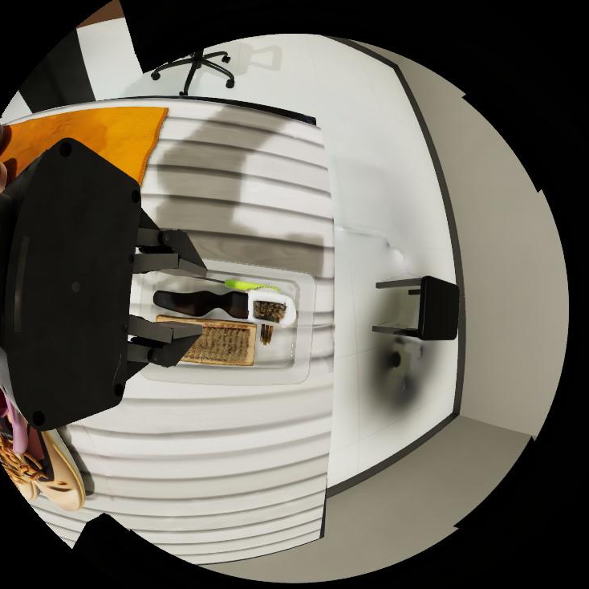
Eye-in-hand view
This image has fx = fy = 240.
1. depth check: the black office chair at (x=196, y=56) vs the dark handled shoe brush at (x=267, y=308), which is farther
The black office chair
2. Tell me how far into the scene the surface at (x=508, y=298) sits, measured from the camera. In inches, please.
49.5 in
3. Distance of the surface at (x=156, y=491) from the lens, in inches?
8.0 in
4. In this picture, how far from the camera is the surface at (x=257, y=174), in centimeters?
27.8 cm
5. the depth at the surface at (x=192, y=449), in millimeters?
232 mm
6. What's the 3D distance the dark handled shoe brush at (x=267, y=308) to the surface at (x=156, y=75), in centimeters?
157.7 cm
